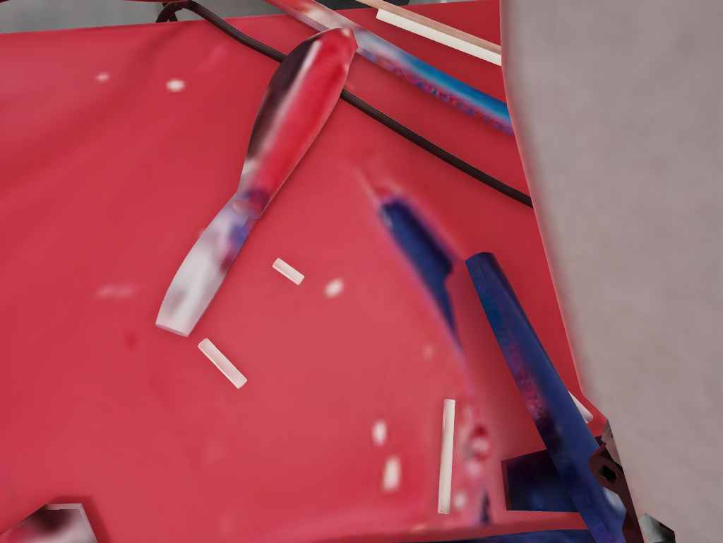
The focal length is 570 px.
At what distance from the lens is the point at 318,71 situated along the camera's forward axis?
248 mm

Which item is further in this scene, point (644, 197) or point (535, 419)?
point (535, 419)

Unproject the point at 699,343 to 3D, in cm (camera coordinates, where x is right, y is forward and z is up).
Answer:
(4.7, 7.8, -1.0)

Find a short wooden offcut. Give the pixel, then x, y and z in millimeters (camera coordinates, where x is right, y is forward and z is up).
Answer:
(449, 419), at (34, 220, -58)

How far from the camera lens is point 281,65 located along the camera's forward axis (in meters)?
0.25

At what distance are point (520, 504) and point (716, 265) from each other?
0.17 meters

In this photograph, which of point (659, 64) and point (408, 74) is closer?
point (659, 64)

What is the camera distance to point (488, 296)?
9.10 inches

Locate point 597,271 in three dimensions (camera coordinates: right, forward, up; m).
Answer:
(0.036, 0.087, 0.000)

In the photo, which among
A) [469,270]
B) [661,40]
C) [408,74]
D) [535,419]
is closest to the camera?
[661,40]

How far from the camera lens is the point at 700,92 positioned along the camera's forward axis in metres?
0.07

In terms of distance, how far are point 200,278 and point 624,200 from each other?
0.566 ft

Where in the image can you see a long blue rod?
(486,111)

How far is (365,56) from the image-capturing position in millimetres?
276

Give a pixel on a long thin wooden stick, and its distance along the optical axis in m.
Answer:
(463, 47), 0.292 m

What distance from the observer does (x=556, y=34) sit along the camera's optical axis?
0.08 metres

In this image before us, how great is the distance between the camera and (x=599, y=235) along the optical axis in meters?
0.08

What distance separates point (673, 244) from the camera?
0.247ft

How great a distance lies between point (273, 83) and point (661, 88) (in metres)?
0.20
